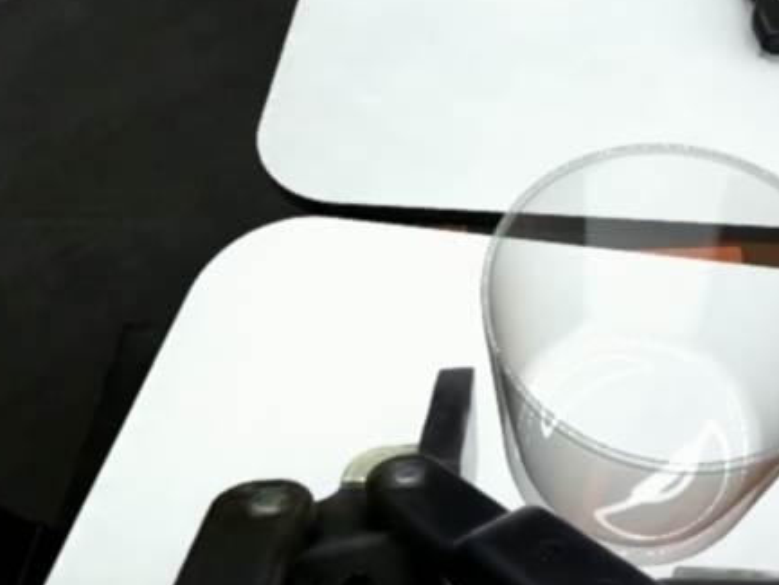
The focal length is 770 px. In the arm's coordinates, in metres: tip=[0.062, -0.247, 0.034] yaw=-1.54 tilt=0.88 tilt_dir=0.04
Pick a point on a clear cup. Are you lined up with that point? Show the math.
Clear cup: pixel (742, 287)
Spot straight below the gripper: (640, 484)
Gap right in the picture ≈ 0.026 m
Gap up in the picture ≈ 0.040 m
Picture right, in the arm's axes = (cos(yaw), sin(yaw)) = (cos(-1.54), sin(-1.54)) = (0.031, -1.000)
Picture up, in the arm's axes = (-sin(yaw), cos(yaw)) = (1.000, 0.031)
Move = gap right × picture right + gap up × picture up = 0.026 × (0.031, -1.000) + 0.040 × (1.000, 0.031) = (0.041, -0.025) m
Target = tip + move = (0.062, -0.247) + (0.041, -0.025) = (0.103, -0.272) m
Length of the move = √(0.041² + (-0.025)²) = 0.048 m
Lined up (within 0.02 m)? 0.048 ≥ 0.02, so no
